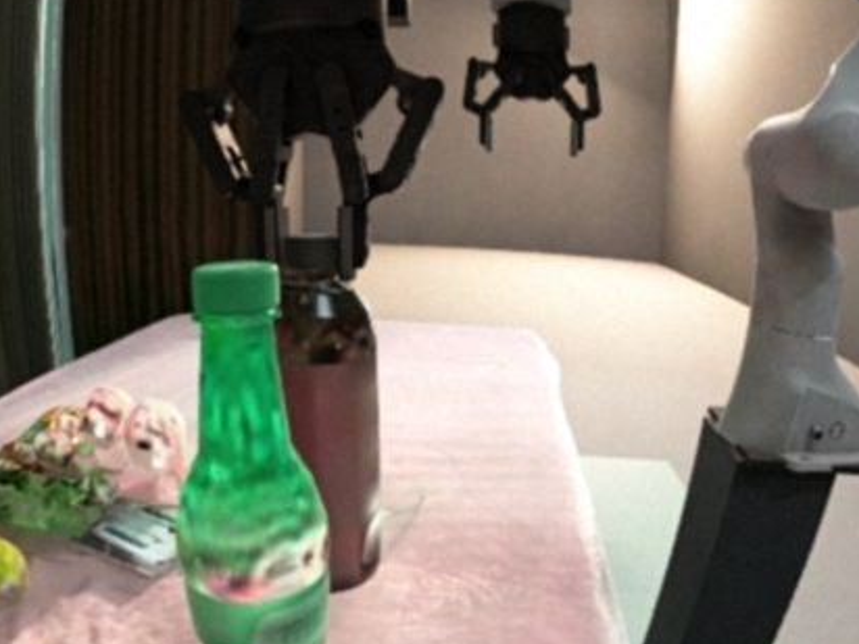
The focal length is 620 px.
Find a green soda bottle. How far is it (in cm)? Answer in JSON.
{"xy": [230, 517], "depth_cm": 21.5}
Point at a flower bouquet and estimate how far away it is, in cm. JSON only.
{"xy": [132, 426], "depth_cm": 46.8}
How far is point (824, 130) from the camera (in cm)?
42.9
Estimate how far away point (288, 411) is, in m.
0.297
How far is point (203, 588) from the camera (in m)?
0.224
